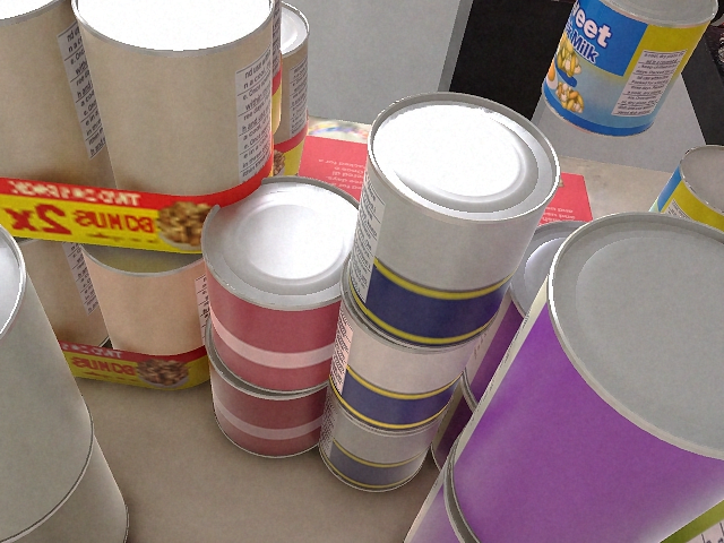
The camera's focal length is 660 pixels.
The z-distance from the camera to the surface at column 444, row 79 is 111.4cm.
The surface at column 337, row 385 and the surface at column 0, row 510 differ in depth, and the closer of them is the surface at column 0, row 510.
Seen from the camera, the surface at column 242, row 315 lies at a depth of 27.4cm.
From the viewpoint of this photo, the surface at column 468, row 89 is 102.2cm away.
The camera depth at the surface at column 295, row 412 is 33.0cm.
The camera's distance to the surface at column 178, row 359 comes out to 36.2cm.
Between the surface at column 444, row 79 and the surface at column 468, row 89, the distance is 10.4cm.
